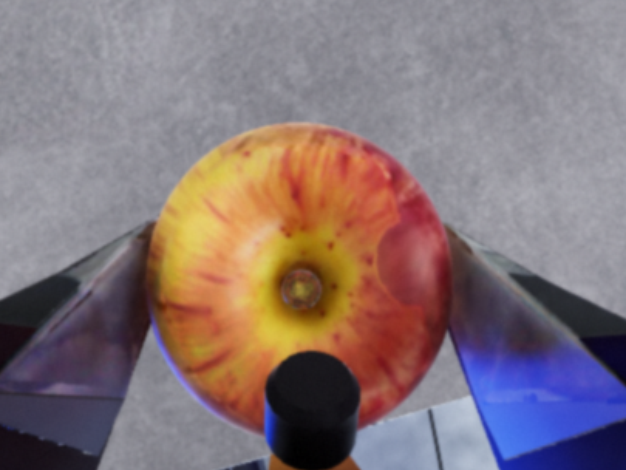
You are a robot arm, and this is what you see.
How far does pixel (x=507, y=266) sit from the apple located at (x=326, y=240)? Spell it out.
Four centimetres.
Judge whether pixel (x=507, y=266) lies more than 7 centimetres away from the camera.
Yep.
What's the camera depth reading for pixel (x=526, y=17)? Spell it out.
Twenty-four centimetres.
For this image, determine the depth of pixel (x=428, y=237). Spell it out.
Eleven centimetres.
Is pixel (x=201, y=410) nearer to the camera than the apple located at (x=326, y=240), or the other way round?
The apple located at (x=326, y=240).
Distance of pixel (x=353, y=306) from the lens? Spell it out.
Eleven centimetres.
